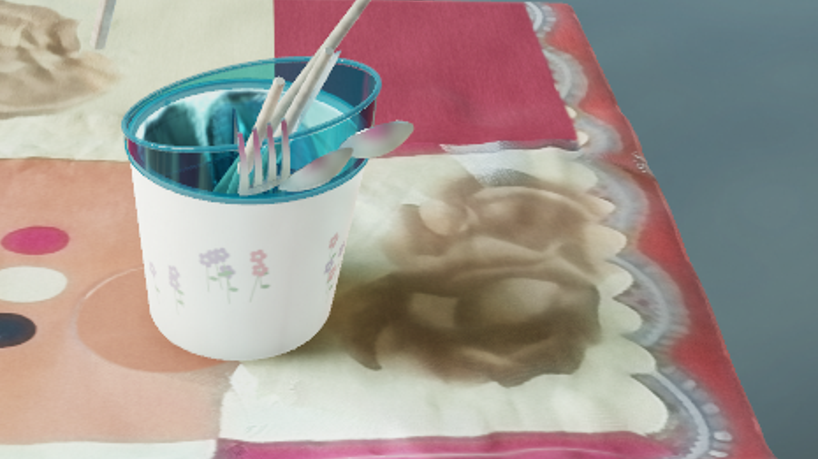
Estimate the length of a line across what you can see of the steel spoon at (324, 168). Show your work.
True size: about 3.5 cm
Opposite edges: (285, 189), (351, 154)
Size in pixels = sqrt((351 - 285)^2 + (189 - 154)^2) = 75 px
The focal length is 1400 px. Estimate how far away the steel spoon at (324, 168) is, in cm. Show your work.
Depth = focal length * true size / size in pixels = 1400 * 3.5 / 75 = 65.3 cm
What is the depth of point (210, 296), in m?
0.702
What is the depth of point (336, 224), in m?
0.705
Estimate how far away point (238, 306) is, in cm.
70.5
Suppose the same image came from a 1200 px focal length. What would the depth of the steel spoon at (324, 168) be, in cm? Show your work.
Depth = focal length * true size / size in pixels = 1200 * 3.5 / 75 = 56.0 cm
